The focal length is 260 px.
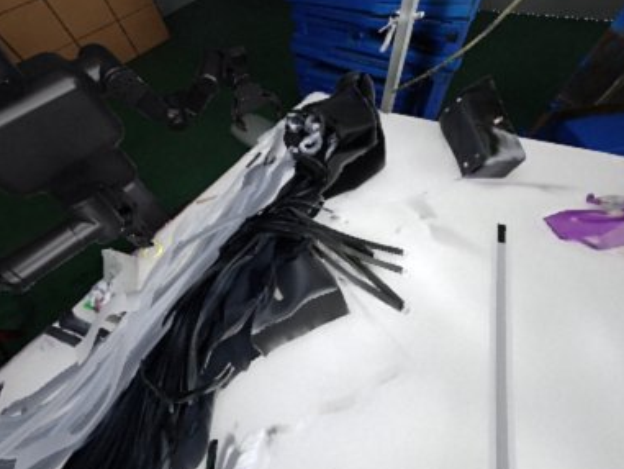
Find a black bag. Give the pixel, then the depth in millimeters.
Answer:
[367,146], 806 millimeters

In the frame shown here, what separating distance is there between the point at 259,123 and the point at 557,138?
1.761m

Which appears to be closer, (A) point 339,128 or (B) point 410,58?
(A) point 339,128

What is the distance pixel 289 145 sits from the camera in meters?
0.991

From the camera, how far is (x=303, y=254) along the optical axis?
71.9cm

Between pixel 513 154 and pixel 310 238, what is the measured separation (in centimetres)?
61.8

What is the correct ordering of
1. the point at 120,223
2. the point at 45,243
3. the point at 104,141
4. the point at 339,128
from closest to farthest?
the point at 45,243, the point at 120,223, the point at 104,141, the point at 339,128

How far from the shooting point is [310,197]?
836mm

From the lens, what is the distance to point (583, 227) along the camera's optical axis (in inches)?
29.22

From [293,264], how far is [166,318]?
36.1cm

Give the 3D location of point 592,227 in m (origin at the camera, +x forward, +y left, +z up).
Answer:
(0.733, -0.679, 0.026)

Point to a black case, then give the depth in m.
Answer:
(479, 136), 0.806 m

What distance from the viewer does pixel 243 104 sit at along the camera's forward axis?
2.310ft

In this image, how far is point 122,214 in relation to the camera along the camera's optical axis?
2.236 feet

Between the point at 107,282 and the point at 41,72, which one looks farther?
the point at 107,282

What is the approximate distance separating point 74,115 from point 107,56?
0.181m

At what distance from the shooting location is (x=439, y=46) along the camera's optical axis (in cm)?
107.4

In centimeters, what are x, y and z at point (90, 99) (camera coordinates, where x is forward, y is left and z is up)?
(56.1, 56.3, 34.0)

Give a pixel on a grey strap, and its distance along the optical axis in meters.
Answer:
[497,430], 0.588 meters

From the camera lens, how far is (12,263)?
1.504ft
